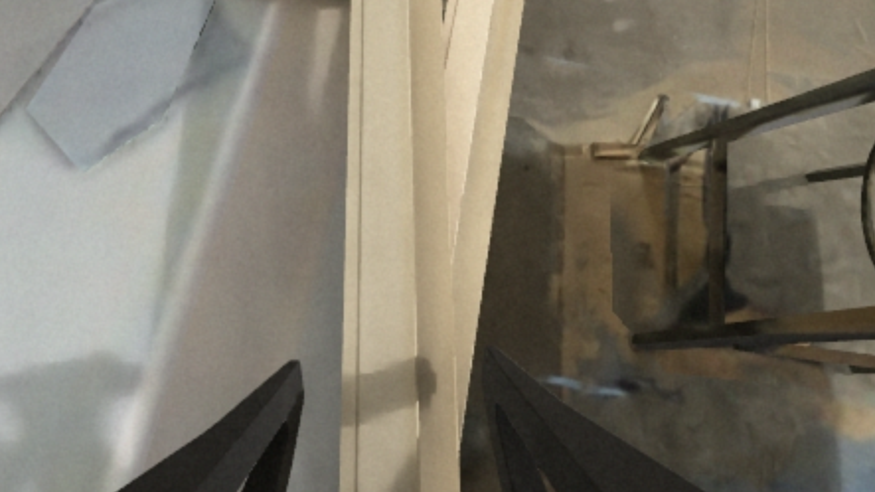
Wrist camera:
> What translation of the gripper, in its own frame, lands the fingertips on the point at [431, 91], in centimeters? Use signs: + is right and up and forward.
(1.6, 7.4, 6.9)
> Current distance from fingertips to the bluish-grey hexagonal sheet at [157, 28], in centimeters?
25.5
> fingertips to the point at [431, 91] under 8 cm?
no
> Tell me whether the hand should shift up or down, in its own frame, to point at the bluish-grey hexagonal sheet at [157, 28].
up
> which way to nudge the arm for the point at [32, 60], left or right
left
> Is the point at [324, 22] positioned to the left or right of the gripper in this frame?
left
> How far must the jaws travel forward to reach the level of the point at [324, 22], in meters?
0.185
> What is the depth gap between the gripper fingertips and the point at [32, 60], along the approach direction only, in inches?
6.5
